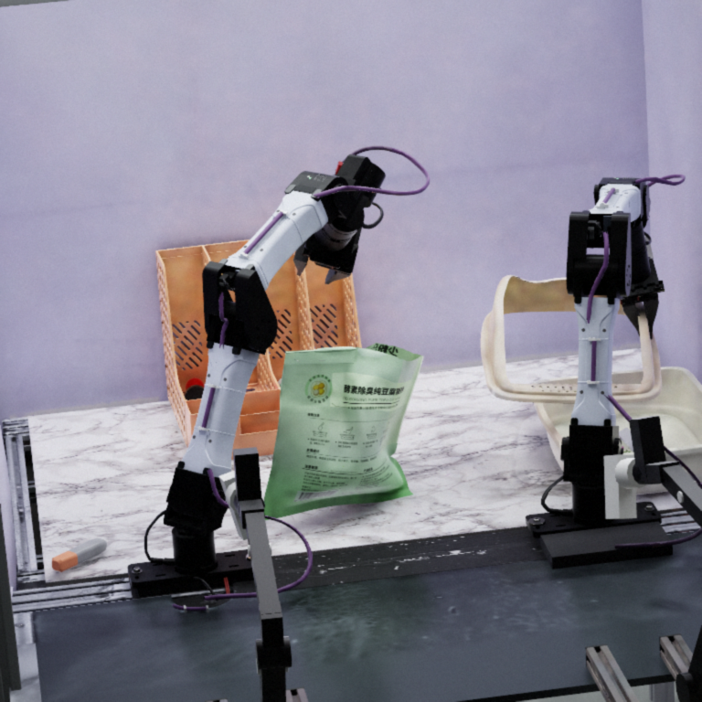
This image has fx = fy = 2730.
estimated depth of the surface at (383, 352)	4.30 metres
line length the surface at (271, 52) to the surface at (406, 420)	0.67 metres
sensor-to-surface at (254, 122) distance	4.69 metres
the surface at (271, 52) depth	4.66 metres
